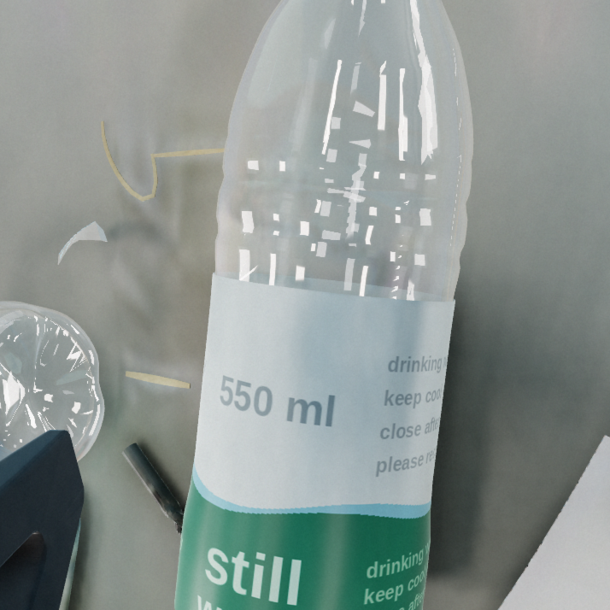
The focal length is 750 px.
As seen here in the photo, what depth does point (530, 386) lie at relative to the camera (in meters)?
0.202

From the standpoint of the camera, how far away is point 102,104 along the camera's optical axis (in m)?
0.257

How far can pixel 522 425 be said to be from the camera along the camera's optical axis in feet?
0.668

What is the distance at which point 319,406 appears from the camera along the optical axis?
0.534 ft

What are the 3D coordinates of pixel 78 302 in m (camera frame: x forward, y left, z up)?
(0.263, 0.078, 0.001)

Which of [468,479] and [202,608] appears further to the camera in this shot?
[468,479]

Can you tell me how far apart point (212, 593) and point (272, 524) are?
0.076ft

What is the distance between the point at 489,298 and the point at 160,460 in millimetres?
121

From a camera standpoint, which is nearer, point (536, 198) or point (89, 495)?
point (536, 198)

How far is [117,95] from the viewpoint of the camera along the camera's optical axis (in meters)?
0.254

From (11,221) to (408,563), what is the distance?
0.186 metres

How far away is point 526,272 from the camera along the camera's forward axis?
20.2cm

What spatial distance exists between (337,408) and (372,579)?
0.131ft

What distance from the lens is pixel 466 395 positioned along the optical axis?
210mm

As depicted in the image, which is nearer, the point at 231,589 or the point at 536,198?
the point at 231,589

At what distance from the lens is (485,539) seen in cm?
20.9

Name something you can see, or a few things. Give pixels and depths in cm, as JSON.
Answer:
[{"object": "clear water bottle", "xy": [313, 220], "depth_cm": 15.9}]

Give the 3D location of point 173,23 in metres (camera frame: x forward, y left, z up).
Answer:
(0.244, 0.042, 0.091)
